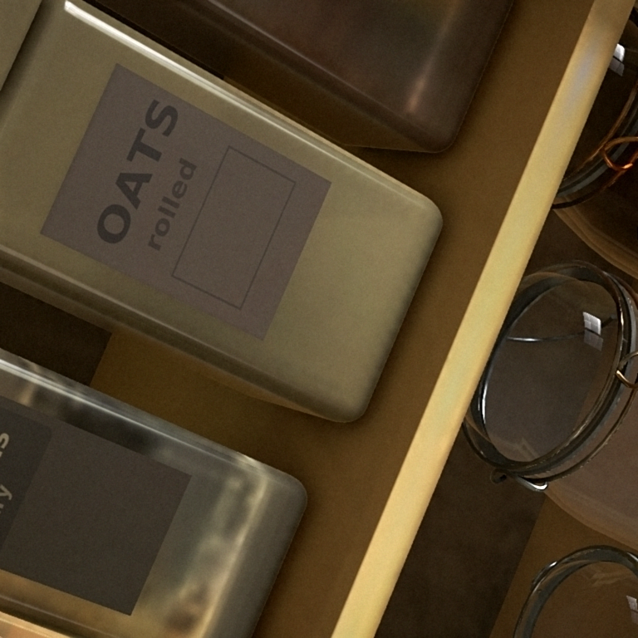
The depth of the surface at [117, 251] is 0.692 metres.
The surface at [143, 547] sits 0.727 metres from the camera.
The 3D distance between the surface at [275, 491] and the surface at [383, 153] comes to 0.170 metres.
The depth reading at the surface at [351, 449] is 0.768 metres.
